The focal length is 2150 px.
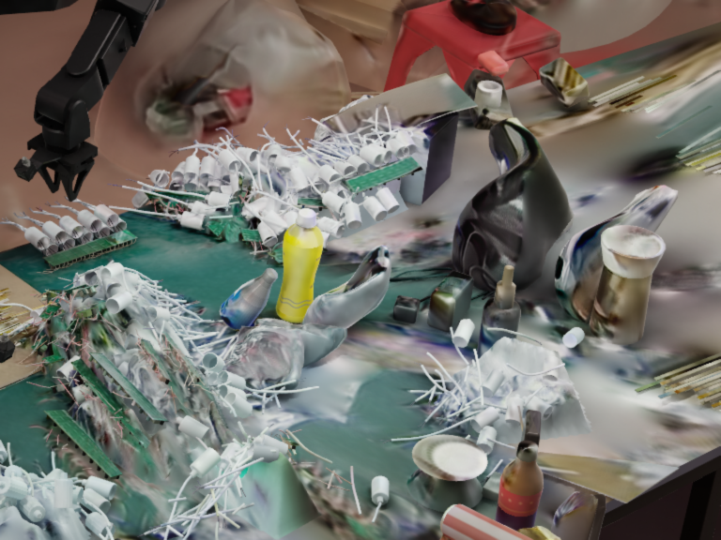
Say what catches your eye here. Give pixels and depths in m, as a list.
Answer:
- tea tumbler (630, 256): 3.626 m
- black bag (524, 228): 3.851 m

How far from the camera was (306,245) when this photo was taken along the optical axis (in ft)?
11.770

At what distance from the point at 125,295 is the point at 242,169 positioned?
1.834 ft

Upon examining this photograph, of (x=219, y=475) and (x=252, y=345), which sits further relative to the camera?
(x=252, y=345)

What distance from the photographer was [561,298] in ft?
12.475

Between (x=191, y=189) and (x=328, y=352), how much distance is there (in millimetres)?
556

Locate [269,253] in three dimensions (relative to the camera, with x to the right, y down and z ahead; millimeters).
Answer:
(-161, -29, 3823)

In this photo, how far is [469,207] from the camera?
12.741ft

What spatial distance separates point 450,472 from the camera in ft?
10.691

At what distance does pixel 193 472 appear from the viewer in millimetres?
3203

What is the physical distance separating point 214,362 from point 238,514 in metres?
0.335

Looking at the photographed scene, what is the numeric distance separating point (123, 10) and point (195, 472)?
0.818 meters

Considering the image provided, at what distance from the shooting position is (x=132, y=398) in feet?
10.861

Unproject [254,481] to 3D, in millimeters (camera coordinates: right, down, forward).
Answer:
(-158, 316, 3207)

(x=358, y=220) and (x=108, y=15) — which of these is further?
(x=358, y=220)

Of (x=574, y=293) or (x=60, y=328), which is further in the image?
(x=574, y=293)

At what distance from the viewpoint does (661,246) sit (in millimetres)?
3671

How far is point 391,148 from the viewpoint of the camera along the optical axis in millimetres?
3901
